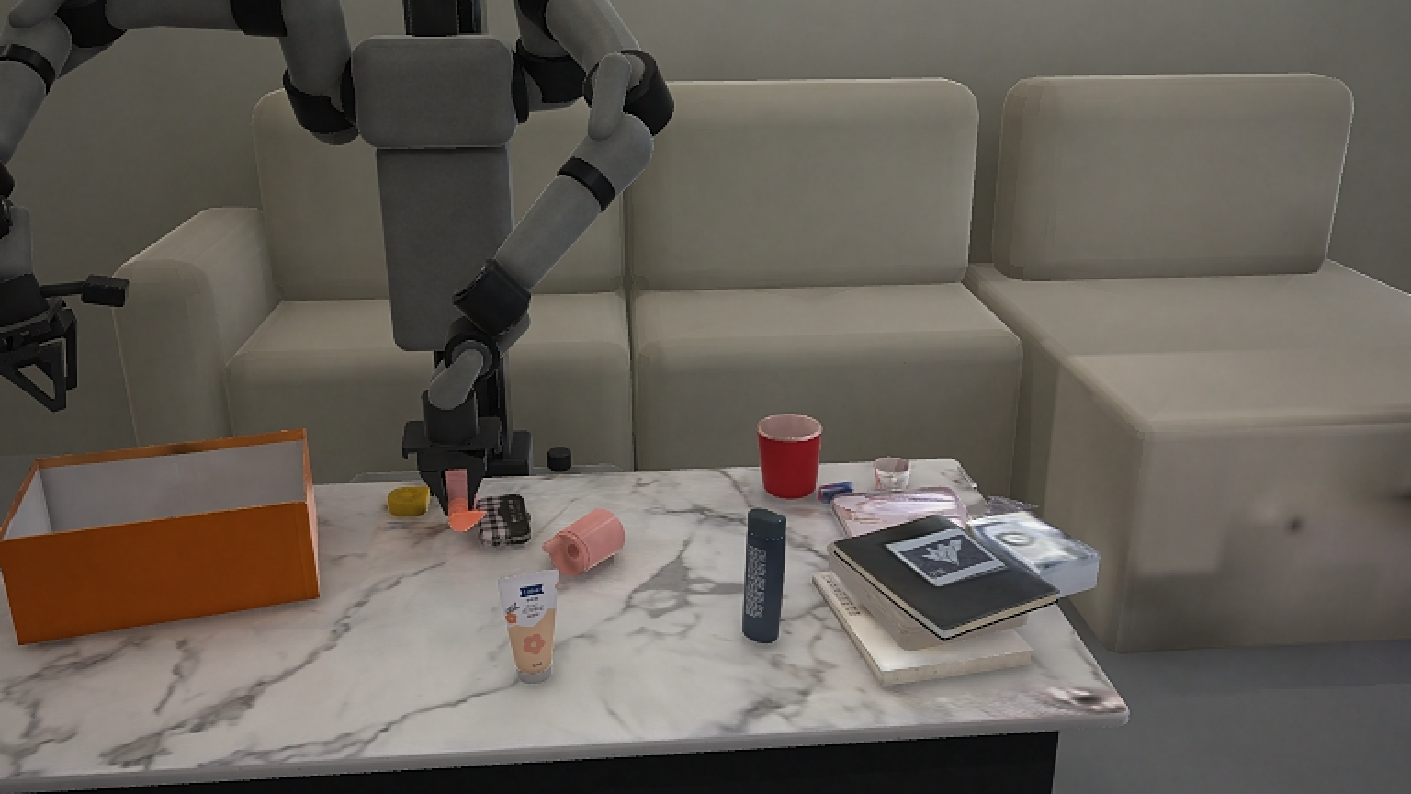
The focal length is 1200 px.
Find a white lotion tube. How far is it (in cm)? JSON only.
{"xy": [531, 596], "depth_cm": 108.1}
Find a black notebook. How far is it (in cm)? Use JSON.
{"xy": [903, 567], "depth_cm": 118.9}
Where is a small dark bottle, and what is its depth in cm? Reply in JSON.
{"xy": [757, 622], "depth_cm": 115.2}
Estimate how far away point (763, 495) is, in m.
1.47
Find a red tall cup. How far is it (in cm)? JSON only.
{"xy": [792, 467], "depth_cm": 143.5}
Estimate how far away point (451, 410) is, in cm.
125.6
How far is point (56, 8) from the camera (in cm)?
138.8
